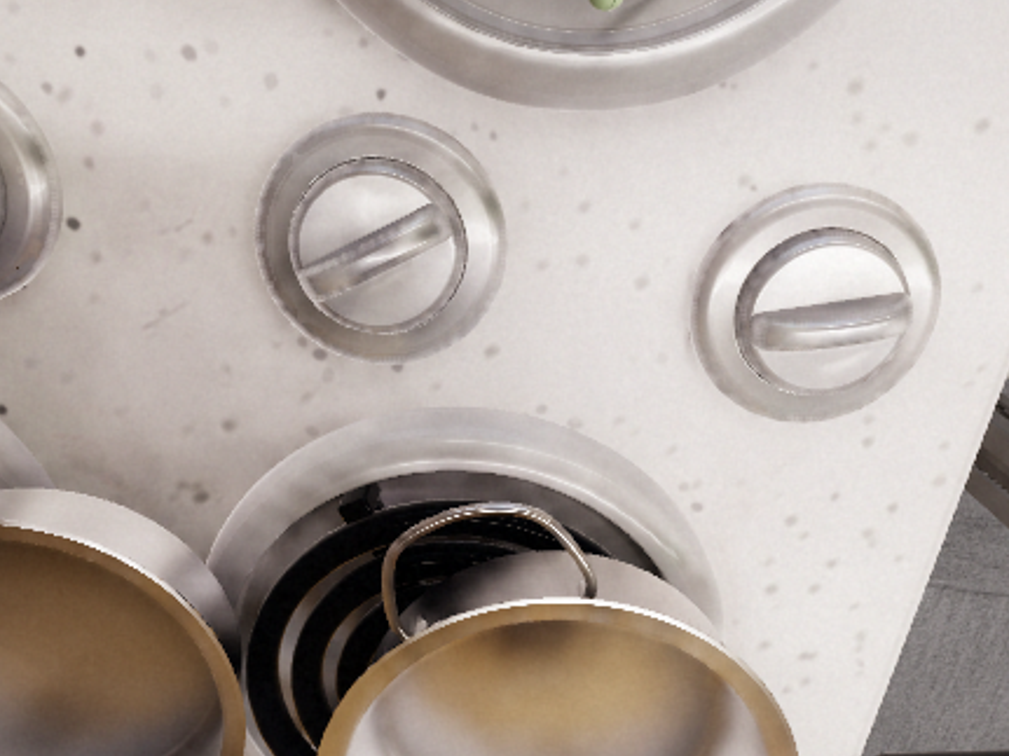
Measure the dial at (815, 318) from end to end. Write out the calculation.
True size ≈ 3.4 cm
Edge pixels: (760, 374), (884, 250)
Size in the image = √((884 − 760)² + (374 − 250)²) = 175 px
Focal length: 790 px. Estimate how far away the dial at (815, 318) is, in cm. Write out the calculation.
Distance = focal length × true size / size in the image = 790 × 3.4 / 175 = 15.3 cm
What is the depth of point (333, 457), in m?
0.174
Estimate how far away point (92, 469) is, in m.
0.185
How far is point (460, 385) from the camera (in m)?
0.178
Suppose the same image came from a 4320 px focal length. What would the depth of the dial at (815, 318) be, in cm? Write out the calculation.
Distance = focal length × true size / size in the image = 4320 × 3.4 / 175 = 83.9 cm
